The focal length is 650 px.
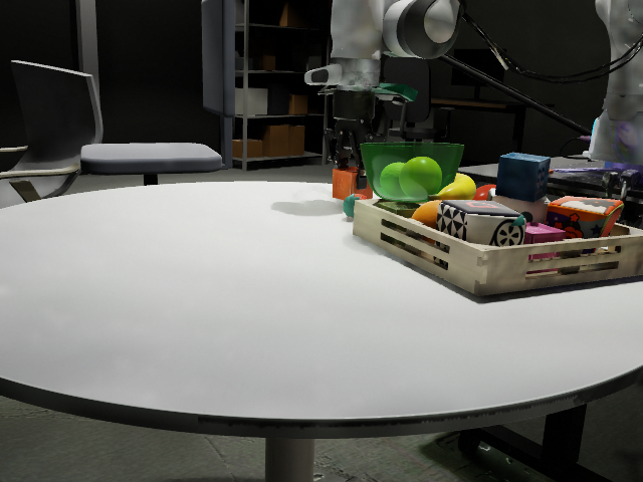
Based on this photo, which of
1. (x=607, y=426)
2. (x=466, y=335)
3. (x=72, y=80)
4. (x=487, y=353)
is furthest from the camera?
(x=72, y=80)

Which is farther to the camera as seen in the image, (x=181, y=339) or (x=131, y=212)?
(x=131, y=212)

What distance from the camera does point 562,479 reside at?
1495mm

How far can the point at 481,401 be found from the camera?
49.5cm

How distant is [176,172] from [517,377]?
170.3cm

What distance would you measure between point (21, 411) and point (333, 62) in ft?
4.671

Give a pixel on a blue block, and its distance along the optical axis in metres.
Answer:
(527, 171), 0.864 metres

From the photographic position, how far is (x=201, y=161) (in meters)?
2.104

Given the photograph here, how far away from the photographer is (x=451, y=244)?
30.11 inches

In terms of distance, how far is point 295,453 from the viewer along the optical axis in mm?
991

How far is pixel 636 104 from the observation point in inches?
51.90

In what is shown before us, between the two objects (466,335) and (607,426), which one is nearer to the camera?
(466,335)

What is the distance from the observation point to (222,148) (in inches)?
92.23

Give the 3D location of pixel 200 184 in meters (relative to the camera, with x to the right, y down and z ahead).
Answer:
(-0.252, -0.118, 1.358)

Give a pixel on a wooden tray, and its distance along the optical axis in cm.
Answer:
(473, 276), 73.2 cm

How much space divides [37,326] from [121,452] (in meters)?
1.232

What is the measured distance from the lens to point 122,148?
7.531 feet

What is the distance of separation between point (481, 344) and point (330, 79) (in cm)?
65.2

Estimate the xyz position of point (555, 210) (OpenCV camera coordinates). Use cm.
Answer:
(30.2, -4.0, 84.4)
